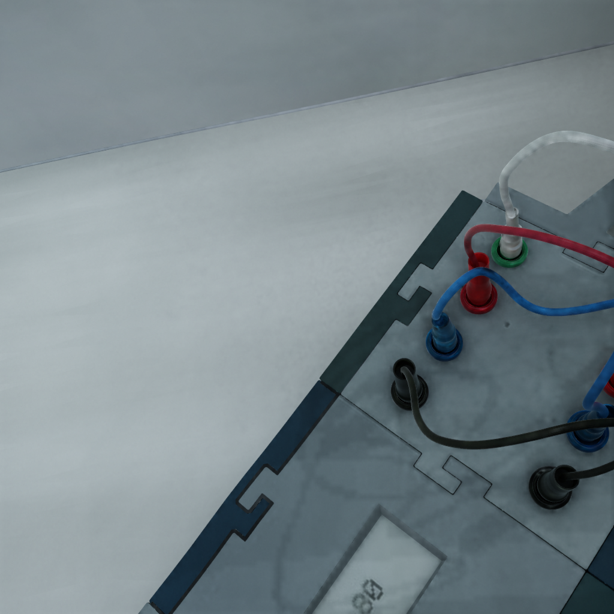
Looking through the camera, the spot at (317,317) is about 35.3 cm away.
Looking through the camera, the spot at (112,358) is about 37.1 cm away.
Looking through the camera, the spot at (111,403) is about 35.9 cm away.
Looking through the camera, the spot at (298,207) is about 38.4 cm away.
